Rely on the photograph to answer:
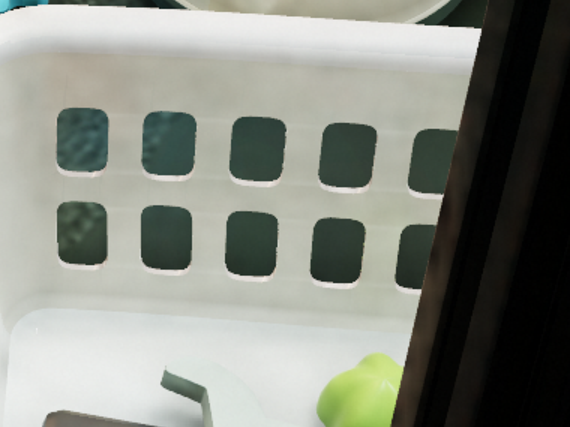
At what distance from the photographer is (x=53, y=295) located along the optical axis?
1200 millimetres

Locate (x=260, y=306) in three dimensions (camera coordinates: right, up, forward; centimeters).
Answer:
(-0.7, -2.8, 120.3)

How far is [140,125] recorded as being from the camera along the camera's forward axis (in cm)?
115.0

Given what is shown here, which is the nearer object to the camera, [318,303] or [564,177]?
[564,177]

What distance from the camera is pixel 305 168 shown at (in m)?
1.161

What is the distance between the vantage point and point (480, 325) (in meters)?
0.507

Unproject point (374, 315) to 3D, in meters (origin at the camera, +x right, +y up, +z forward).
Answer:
(0.026, -0.030, 1.205)

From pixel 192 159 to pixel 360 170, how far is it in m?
0.052

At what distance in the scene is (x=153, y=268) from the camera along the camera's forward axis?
119.5 centimetres

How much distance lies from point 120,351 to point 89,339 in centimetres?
1.0

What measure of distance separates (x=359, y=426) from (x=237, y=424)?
0.037 m

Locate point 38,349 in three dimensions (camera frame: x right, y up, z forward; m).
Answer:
(-0.073, -0.040, 1.197)

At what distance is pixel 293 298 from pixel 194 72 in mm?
98

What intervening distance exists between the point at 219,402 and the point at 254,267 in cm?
7.6

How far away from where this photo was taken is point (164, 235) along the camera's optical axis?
123.2 centimetres

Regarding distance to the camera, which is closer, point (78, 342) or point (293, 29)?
point (293, 29)

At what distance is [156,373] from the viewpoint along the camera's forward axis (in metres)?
1.196

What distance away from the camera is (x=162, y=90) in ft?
3.736

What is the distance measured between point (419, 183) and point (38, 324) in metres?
0.132

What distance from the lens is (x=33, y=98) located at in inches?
44.89

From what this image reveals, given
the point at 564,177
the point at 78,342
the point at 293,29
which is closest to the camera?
the point at 564,177

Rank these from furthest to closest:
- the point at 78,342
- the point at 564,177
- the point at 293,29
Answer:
the point at 78,342 → the point at 293,29 → the point at 564,177
